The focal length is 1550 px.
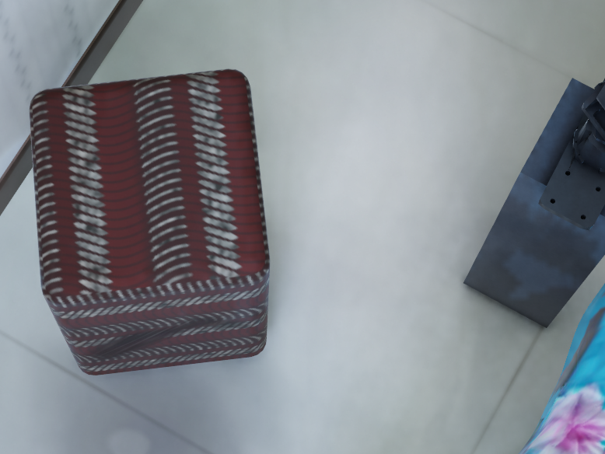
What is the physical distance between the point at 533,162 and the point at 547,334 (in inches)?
20.50

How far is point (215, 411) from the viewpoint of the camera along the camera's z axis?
2.26 meters

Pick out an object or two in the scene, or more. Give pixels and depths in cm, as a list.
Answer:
- stool (124,222): 185.0 cm

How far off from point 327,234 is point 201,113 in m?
0.51

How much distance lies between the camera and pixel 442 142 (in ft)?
7.87

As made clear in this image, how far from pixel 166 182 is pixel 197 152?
2.12 inches

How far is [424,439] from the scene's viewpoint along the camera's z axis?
2.26 meters

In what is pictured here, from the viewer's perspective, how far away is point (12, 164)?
228.3 cm

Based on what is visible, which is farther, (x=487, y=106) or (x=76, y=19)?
(x=487, y=106)

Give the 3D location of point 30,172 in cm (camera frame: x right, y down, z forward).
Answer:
(-41.6, -8.4, 236.4)

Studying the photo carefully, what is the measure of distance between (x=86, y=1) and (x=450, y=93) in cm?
58.7

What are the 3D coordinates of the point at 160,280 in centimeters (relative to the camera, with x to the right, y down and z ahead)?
(-16.8, 6.3, 183.5)

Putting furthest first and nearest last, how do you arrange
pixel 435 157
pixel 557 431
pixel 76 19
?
1. pixel 435 157
2. pixel 76 19
3. pixel 557 431

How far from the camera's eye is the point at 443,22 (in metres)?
2.46

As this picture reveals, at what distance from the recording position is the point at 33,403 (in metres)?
2.26

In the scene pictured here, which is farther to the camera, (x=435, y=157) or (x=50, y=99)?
(x=435, y=157)

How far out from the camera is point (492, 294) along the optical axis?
230.5 cm

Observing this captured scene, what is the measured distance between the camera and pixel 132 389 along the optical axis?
2268mm
